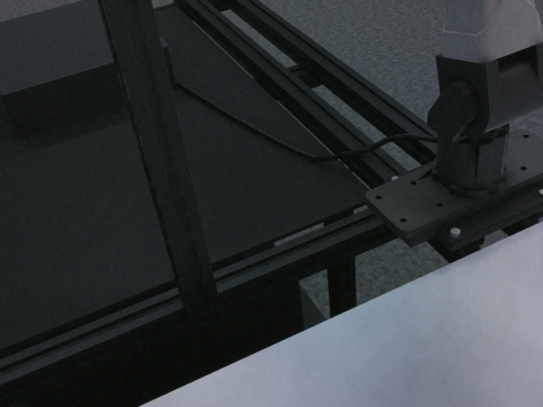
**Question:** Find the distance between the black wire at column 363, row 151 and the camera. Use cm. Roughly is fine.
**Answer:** 72 cm

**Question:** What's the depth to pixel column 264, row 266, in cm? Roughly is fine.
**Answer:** 64 cm

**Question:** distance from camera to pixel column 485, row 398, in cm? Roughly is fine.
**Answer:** 48 cm

